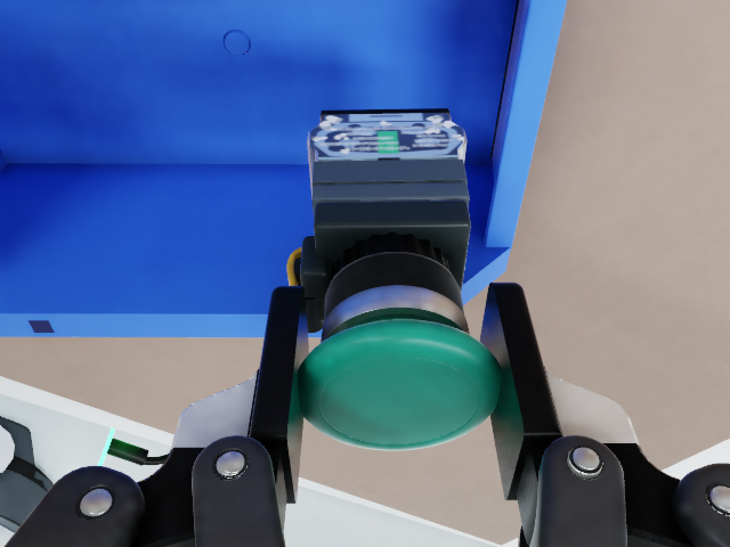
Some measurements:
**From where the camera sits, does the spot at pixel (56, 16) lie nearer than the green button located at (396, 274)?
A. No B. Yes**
A

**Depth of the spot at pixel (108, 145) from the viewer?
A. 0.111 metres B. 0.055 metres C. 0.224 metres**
C

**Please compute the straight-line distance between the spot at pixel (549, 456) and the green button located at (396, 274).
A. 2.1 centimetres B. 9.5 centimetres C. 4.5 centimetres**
C

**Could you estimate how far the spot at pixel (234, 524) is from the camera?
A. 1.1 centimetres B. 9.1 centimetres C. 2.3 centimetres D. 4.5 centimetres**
B

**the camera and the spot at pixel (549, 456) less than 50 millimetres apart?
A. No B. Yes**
A

